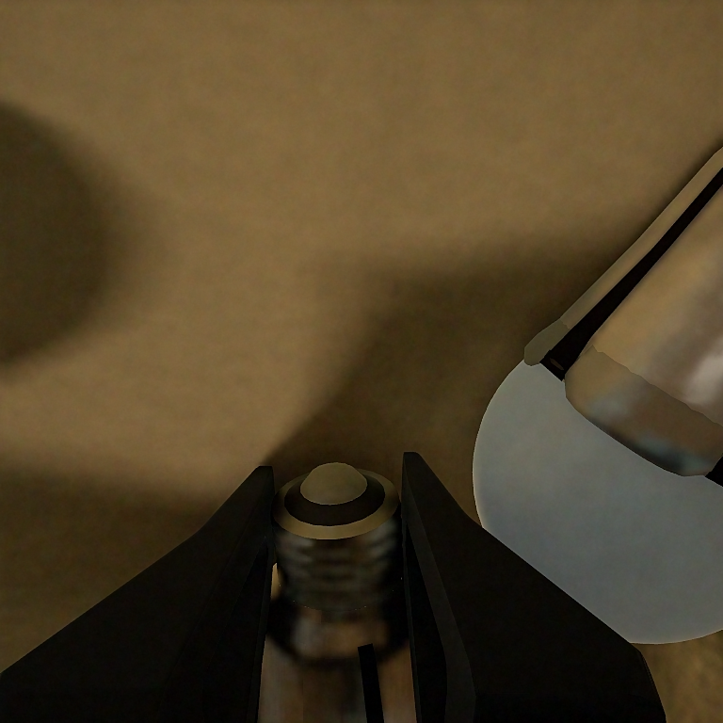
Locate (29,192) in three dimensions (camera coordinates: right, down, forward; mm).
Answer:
(-48, -25, 111)

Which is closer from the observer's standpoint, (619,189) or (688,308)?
(688,308)

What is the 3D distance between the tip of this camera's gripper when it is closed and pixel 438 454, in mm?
24

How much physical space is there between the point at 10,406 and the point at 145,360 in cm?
2.4

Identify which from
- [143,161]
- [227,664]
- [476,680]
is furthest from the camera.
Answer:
[227,664]

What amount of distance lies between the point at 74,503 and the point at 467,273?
0.284ft

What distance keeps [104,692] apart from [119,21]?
0.083 metres

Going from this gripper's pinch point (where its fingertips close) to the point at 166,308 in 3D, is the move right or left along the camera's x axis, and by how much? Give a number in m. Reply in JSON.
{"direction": "left", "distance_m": 0.028}

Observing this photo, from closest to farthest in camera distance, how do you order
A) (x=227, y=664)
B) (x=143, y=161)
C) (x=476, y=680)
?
(x=476, y=680), (x=143, y=161), (x=227, y=664)

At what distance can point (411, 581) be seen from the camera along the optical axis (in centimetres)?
14.0

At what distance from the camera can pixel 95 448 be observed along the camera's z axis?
14.0cm

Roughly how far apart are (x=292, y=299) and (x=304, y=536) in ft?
0.140

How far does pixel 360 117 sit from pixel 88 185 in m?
0.042

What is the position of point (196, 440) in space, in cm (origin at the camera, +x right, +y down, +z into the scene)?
(-3.2, 1.5, 14.5)

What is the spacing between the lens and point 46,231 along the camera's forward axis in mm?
114

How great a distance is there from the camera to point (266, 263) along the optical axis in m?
0.127

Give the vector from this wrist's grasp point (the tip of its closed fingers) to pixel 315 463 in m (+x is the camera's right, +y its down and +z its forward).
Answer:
(-0.005, -0.004, 0.000)

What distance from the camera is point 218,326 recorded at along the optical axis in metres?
0.132

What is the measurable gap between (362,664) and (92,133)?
10.1 cm

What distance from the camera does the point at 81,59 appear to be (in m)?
0.102

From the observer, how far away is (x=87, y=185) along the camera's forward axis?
11.2 centimetres

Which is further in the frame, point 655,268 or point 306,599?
point 306,599

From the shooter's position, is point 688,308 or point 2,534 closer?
point 688,308

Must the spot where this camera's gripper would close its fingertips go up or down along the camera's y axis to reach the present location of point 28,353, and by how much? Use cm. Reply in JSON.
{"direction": "up", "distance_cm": 2.6}

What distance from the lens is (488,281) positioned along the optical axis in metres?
0.142

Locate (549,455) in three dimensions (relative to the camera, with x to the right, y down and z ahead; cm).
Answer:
(3.0, 1.5, 12.1)

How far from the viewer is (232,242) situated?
4.86 inches
